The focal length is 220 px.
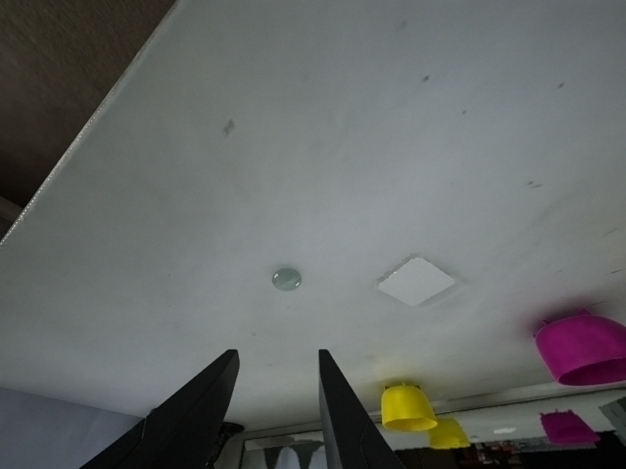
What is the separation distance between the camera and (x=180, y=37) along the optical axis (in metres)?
0.068

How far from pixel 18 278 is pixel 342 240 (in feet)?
0.687

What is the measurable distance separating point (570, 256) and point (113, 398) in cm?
50.8

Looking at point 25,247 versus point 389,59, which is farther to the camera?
point 25,247

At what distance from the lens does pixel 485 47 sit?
0.069 m

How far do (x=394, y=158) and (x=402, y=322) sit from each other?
0.136m

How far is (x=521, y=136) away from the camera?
3.37 inches

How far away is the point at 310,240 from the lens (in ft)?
0.392

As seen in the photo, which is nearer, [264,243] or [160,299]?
[264,243]

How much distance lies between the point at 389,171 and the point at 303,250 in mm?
61

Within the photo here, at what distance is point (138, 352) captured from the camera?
0.684 feet

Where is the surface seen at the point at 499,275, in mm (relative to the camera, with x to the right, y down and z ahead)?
(119, 26, 138)

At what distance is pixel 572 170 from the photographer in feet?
0.310

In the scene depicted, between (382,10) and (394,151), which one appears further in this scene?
(394,151)

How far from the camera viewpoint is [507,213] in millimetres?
108

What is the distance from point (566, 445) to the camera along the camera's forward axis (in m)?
0.232

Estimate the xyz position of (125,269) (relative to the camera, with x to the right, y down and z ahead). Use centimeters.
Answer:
(-11.6, 2.2, 13.4)

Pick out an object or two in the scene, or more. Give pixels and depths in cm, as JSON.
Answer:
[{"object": "clear gem", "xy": [284, 281], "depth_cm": 12.8}, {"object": "white rectangular slab", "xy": [421, 282], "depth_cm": 13.9}, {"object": "magenta container", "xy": [575, 363], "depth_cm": 14.3}, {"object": "yellow container", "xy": [406, 401], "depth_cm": 23.6}]
